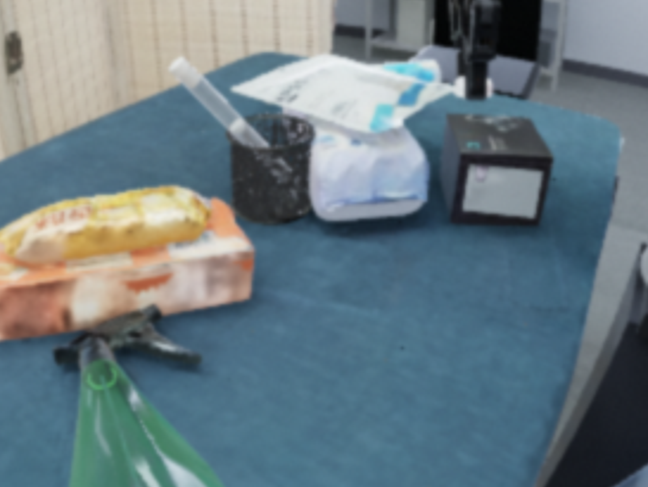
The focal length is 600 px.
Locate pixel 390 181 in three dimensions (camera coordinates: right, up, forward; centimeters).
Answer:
(6.5, 5.8, 58.0)

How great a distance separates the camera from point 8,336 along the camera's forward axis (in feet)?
1.390

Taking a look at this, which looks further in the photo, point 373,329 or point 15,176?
point 15,176

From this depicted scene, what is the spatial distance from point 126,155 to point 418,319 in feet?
1.439

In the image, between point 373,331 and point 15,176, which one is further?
point 15,176

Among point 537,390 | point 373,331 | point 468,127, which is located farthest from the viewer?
point 468,127

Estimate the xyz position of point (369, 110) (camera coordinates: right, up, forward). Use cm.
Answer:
(4.8, 13.2, 59.8)

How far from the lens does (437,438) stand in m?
0.387

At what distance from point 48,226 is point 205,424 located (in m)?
0.191

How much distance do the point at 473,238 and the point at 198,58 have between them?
0.836 m

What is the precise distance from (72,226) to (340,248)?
0.253m

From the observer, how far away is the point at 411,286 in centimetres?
52.4

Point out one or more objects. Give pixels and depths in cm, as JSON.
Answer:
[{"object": "clear stoppered test tube", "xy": [245, 131], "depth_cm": 57.1}, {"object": "black box", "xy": [490, 162], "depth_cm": 57.0}, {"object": "black pen cup", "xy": [252, 200], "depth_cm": 58.7}, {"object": "yellow gold snack pack", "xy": [115, 233], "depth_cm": 43.4}]

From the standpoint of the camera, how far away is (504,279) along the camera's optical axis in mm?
535

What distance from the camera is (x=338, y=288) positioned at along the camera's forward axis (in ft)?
1.700

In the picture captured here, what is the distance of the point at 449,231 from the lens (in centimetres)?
60.0

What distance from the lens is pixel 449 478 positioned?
0.359 metres

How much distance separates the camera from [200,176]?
2.229 feet
